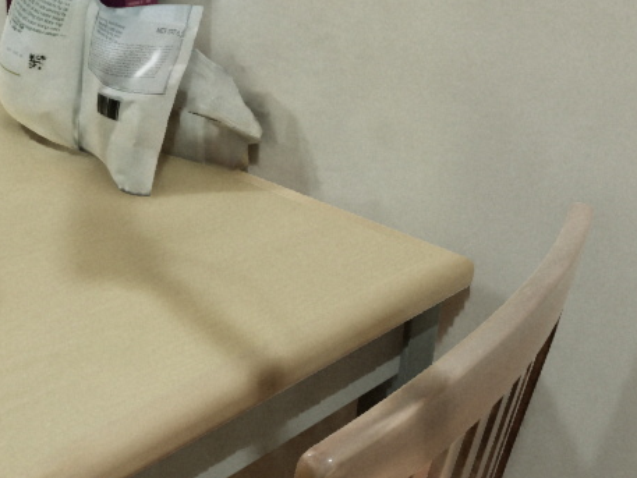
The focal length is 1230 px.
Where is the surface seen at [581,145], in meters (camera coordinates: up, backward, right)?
(0.083, -1.082, 0.233)

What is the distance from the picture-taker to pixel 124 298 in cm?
102.5

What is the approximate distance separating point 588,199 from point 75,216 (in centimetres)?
47.6

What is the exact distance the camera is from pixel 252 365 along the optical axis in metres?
0.942

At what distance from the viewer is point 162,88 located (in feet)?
3.980

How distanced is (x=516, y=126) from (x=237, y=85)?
1.093ft

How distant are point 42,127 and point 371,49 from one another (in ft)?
1.195

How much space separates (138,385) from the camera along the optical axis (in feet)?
2.964

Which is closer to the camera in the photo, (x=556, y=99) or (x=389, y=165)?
(x=556, y=99)

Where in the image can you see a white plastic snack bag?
(120, 57)

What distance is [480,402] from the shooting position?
79.4 centimetres

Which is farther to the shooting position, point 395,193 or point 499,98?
point 395,193

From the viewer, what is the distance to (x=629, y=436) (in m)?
1.138

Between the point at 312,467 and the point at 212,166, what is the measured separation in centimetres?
68.8

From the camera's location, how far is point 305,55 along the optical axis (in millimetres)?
1242

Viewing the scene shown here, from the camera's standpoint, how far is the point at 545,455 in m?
1.202

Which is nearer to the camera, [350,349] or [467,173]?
[350,349]

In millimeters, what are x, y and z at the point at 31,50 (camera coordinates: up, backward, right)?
(191, -1260, -291)
